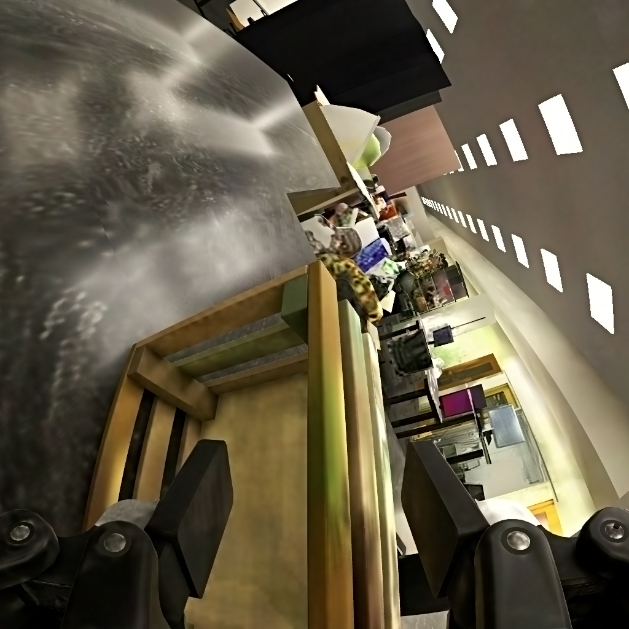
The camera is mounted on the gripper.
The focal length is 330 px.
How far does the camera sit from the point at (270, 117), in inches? roughly 20.3 inches
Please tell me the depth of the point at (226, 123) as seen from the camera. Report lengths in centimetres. roughly 34.2 centimetres
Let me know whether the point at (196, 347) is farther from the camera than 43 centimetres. no
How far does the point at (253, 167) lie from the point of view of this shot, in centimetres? roughly 37.3 centimetres
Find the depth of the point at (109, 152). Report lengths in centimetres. roughly 16.6 centimetres
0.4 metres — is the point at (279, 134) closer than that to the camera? no
